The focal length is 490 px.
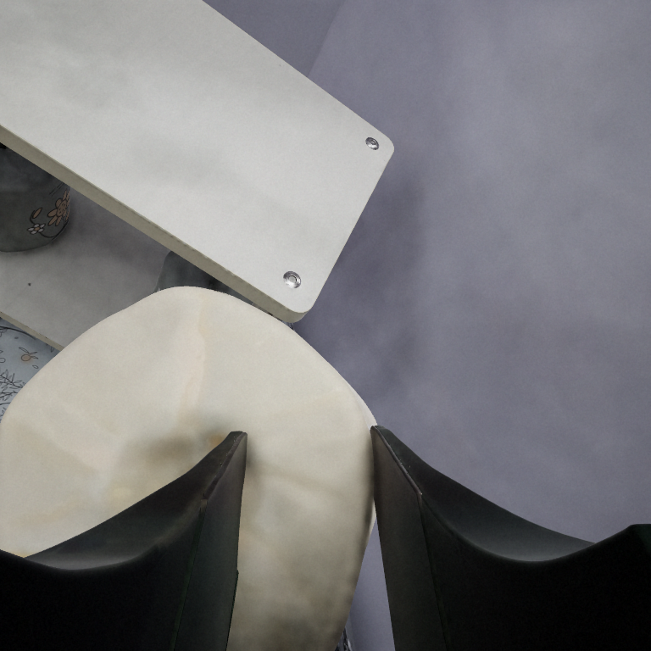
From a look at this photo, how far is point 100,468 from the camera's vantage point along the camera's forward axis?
13.4cm

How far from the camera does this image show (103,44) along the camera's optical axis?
32.3 cm

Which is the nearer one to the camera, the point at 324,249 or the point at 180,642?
the point at 180,642

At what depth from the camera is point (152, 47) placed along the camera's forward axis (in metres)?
0.340

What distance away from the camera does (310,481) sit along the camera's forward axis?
0.434ft

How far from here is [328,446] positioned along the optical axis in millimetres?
135

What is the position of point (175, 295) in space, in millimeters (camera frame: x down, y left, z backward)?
(-9, 45, -146)

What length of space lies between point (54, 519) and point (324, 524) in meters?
0.073

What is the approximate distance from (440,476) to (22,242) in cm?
54.7

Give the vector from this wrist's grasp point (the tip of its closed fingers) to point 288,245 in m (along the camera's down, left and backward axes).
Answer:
(-0.080, 0.020, -0.180)

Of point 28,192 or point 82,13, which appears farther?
point 28,192

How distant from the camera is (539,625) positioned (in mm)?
47

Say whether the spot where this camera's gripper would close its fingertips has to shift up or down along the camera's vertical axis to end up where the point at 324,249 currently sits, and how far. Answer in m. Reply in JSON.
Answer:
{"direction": "up", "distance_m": 0.079}

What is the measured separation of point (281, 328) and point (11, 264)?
0.494 m

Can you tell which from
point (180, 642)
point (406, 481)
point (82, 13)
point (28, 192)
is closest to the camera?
point (180, 642)

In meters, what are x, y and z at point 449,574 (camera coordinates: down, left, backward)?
(0.038, -0.019, -0.075)

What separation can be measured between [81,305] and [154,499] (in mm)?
502

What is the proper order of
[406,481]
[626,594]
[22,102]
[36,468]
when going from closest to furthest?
[626,594] → [406,481] → [36,468] → [22,102]

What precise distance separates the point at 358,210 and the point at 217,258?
0.394 feet

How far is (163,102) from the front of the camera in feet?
1.065

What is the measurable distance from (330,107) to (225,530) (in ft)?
1.194

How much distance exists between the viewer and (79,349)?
0.475ft

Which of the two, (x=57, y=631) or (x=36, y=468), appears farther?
(x=36, y=468)

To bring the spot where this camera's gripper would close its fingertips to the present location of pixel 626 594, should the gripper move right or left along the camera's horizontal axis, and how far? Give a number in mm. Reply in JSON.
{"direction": "right", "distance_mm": 25}

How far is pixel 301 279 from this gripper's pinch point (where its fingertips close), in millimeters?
183

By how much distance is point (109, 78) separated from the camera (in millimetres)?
314

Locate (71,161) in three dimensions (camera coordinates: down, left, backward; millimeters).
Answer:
(-93, 144, -279)
